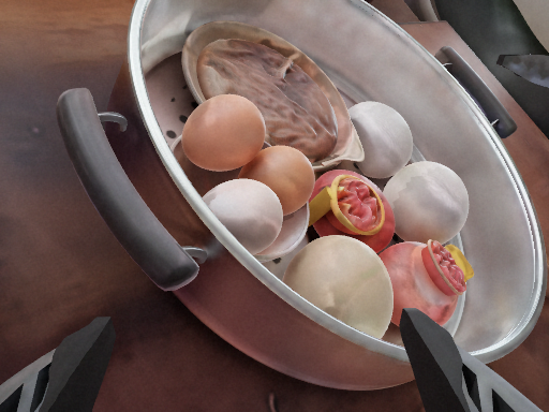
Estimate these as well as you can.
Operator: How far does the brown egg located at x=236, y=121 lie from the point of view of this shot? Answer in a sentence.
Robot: The estimated depth of the brown egg located at x=236, y=121 from the camera is 28.6cm.
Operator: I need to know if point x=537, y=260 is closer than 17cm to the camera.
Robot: no
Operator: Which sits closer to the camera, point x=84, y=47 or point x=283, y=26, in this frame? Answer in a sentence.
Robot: Between point x=84, y=47 and point x=283, y=26, the one that comes first in depth is point x=84, y=47.
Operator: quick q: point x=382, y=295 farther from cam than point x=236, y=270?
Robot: yes
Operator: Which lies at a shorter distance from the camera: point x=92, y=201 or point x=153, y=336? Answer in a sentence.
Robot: Of point x=92, y=201 and point x=153, y=336, the one in front from the camera's view is point x=92, y=201.
